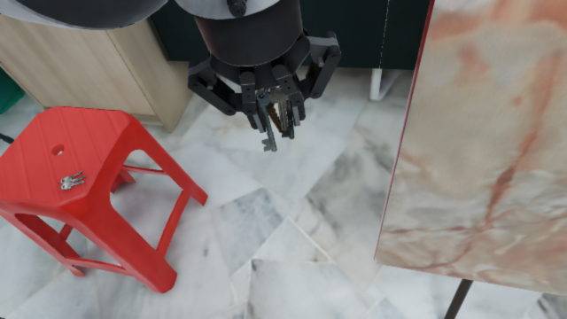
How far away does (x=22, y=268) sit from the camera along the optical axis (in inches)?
43.26

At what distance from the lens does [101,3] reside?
0.093m

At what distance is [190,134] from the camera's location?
53.92 inches

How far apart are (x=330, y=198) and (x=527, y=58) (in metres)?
0.830

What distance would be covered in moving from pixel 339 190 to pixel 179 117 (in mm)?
764

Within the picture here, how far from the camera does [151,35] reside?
120.1cm

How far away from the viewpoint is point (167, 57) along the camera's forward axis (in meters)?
1.288

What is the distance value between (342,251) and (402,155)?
612 millimetres

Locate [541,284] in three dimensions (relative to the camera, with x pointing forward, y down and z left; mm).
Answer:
(637, 240, -494)

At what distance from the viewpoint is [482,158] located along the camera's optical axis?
1.415 ft

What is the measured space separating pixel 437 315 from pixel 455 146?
0.643m

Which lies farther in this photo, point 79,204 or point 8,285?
point 8,285

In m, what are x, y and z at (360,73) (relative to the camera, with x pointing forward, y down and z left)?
(1.465, -0.380, -0.337)

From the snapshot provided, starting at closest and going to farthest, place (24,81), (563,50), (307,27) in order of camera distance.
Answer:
(563,50) → (307,27) → (24,81)

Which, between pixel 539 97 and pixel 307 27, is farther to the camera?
pixel 307 27

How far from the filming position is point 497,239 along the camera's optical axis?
559 millimetres

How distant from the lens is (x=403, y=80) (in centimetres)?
140.7
